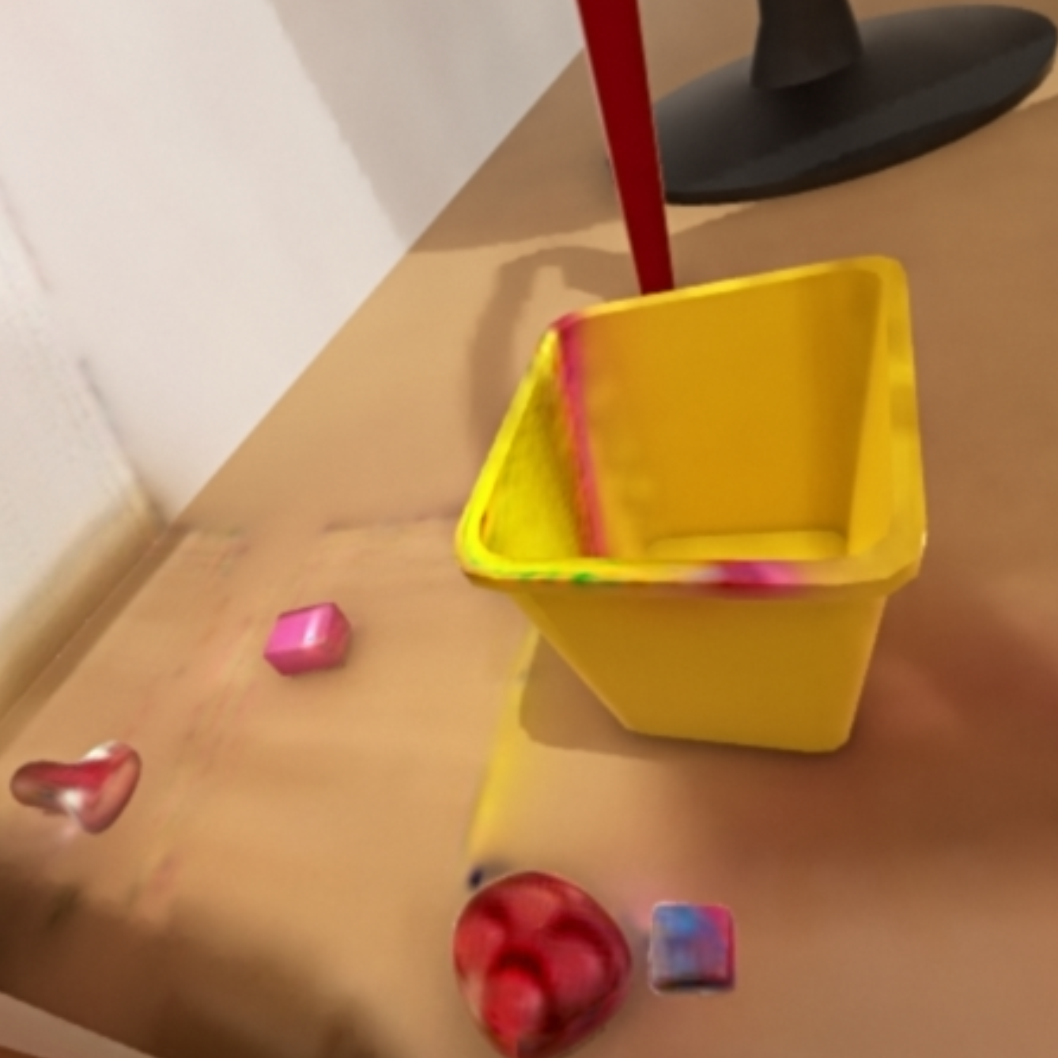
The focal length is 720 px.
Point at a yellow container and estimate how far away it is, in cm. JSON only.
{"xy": [663, 530], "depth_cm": 33.5}
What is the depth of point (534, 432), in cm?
25.0
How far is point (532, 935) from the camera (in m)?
0.212
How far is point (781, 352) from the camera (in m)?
0.266
